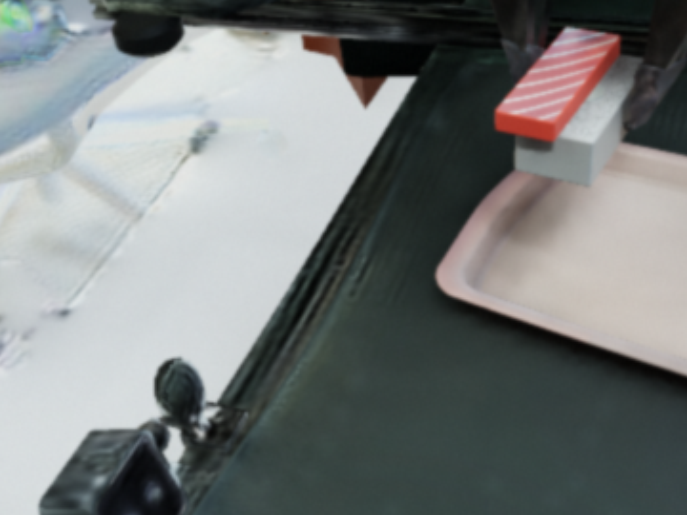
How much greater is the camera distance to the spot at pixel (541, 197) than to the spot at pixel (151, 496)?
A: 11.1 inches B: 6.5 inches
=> B
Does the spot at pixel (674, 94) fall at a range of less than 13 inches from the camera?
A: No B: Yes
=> A
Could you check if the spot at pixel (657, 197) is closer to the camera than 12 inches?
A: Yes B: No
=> B
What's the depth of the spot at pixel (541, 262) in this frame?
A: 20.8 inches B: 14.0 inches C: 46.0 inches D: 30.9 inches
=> A
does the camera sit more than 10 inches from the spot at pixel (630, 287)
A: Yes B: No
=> A
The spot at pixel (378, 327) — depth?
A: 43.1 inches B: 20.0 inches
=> B
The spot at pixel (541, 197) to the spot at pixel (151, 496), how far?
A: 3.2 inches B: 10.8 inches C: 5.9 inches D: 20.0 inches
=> B
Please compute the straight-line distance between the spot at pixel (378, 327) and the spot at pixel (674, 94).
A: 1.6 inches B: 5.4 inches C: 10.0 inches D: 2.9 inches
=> C
